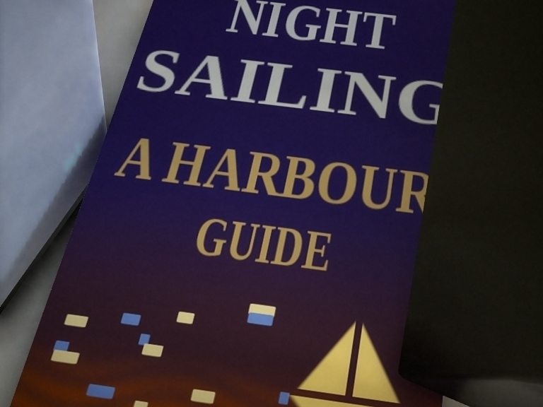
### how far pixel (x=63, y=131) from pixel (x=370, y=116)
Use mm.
The distance is about 90 millimetres.

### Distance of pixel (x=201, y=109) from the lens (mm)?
The depth is 352 millimetres.

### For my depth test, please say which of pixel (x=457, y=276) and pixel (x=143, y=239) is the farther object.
Pixel (x=143, y=239) sits farther back.

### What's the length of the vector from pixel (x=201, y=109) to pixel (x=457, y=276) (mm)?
Close to 135 millimetres.

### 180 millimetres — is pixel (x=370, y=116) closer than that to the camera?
nope

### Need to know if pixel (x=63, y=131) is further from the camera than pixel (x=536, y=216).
yep

